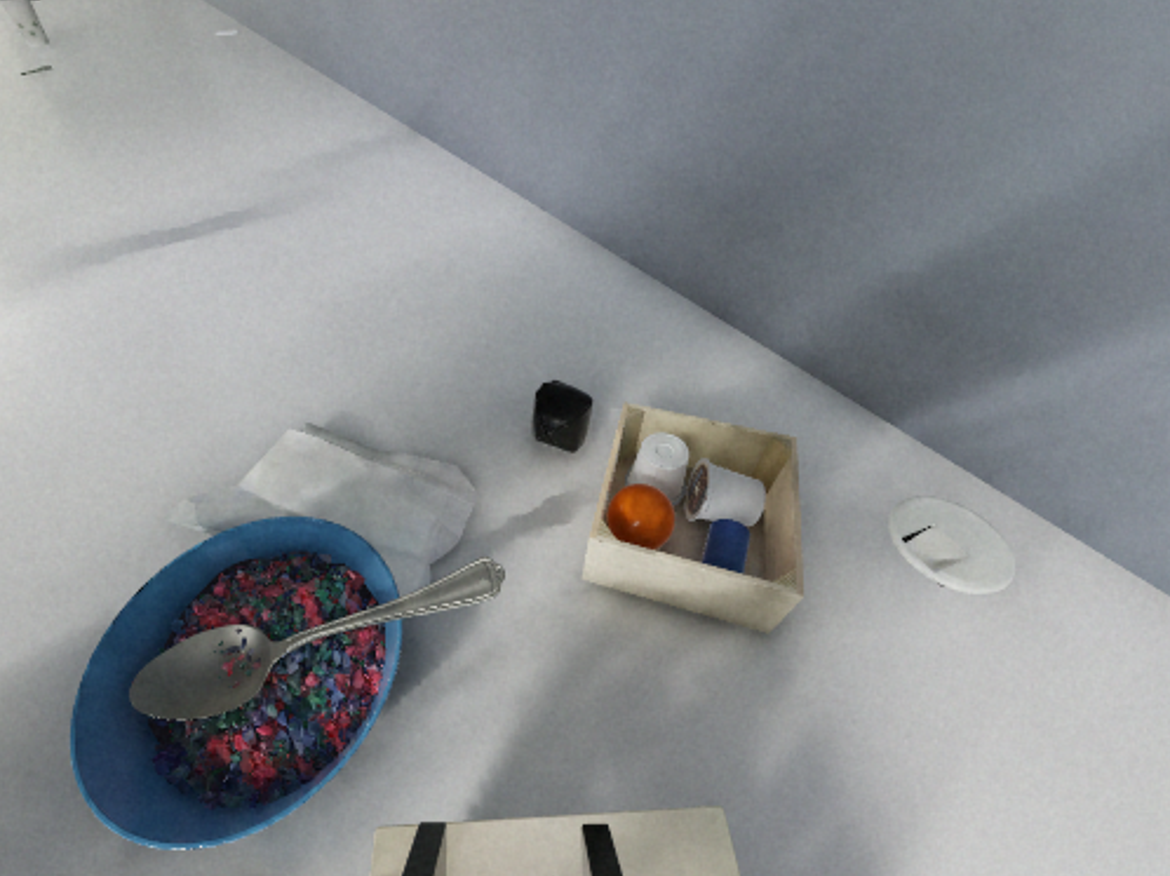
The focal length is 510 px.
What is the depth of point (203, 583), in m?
0.34
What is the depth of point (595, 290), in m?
0.63
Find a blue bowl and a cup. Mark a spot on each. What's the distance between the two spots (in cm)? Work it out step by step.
Blue bowl: at (125, 778), depth: about 26.7 cm
Cup: at (727, 492), depth: about 37.8 cm
Gap in the image plane: about 38.4 cm
Depth gap = 37.8 - 26.7 = 11.1 cm
Total distance = sqrt(gap in the image plane^2 + depth gap^2) = sqrt(38.4^2 + 11.1^2) = 40.0 cm
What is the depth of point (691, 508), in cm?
40.0
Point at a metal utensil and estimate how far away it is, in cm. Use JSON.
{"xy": [160, 679], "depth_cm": 29.4}
